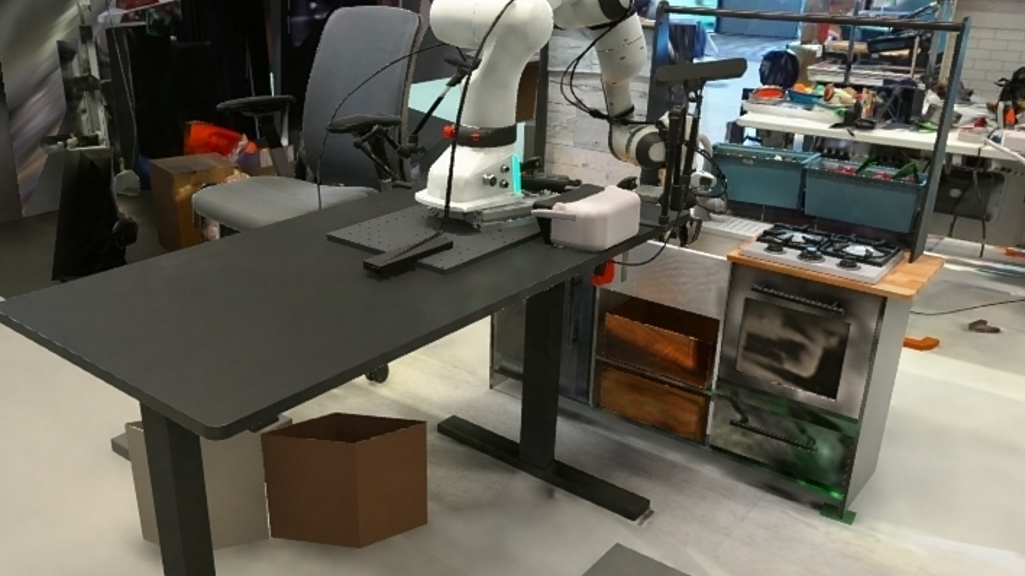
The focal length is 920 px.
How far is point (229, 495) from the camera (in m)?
2.013
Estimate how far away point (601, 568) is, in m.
1.915
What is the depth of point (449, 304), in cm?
147.8
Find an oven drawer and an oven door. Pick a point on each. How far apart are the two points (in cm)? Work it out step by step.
Oven drawer: at (766, 429), depth ≈ 219.9 cm
Oven door: at (821, 320), depth ≈ 204.2 cm
Offset across the image ≈ 26.6 cm
Depth offset = 219.9 - 204.2 = 15.7 cm
Distance = √(offset across the image² + depth offset²) = √(26.6² + 15.7²) = 30.9 cm
